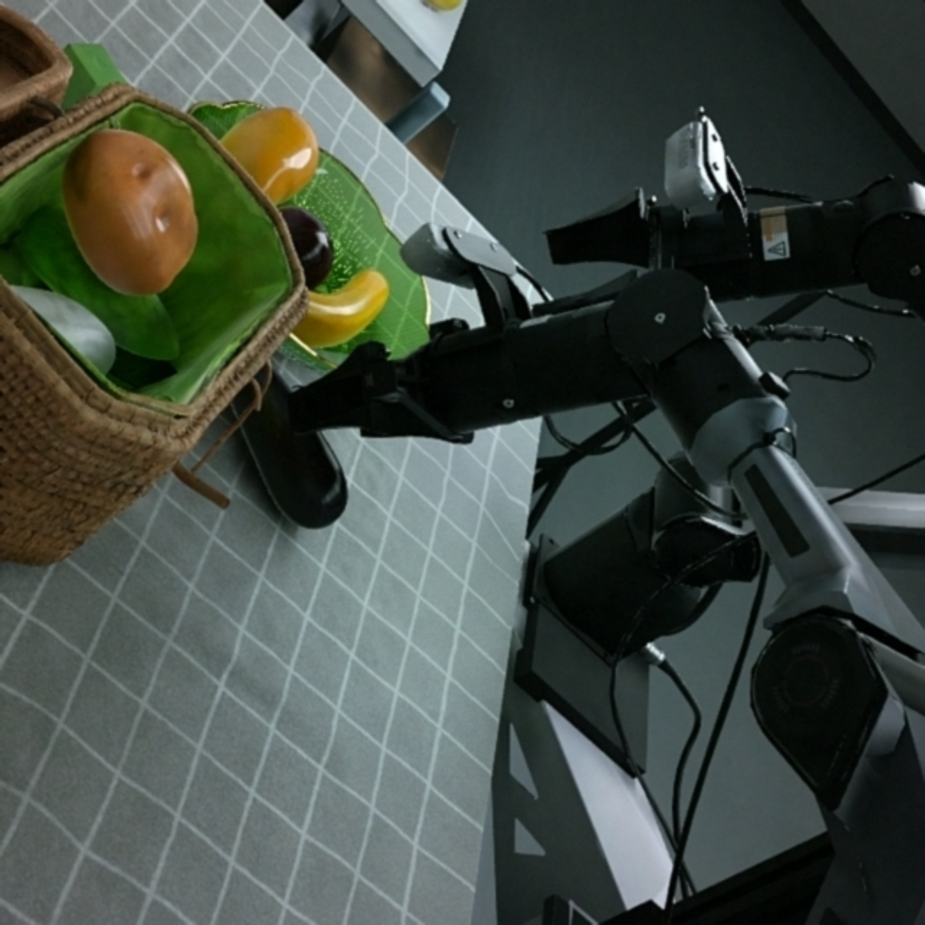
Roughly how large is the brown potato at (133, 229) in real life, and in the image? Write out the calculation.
Physical size ≈ 8.9 cm
Opposite edges: (113, 130), (147, 296)
Apparent size = √((147 - 113)² + (296 - 130)²) = 169 px
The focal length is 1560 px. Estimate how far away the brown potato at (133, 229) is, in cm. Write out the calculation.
Depth = focal length × physical size / apparent size = 1560 × 8.9 / 169 = 82.2 cm
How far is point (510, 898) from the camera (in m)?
1.112
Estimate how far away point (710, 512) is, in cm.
110.5
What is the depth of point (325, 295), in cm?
108.6
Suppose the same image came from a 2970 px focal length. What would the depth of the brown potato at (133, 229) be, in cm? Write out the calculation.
Depth = focal length × physical size / apparent size = 2970 × 8.9 / 169 = 156.4 cm
